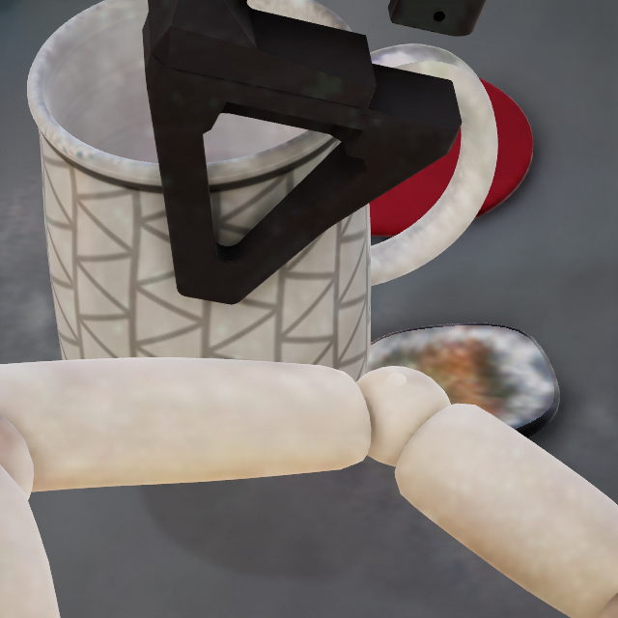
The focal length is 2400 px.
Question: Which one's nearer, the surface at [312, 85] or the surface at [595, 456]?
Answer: surface at [312, 85]

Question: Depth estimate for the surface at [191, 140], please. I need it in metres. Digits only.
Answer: 0.501

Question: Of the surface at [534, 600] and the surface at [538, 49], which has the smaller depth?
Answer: surface at [534, 600]

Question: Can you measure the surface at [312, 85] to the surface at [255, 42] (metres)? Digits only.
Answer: 0.015

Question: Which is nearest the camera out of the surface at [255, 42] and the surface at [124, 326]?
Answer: surface at [255, 42]

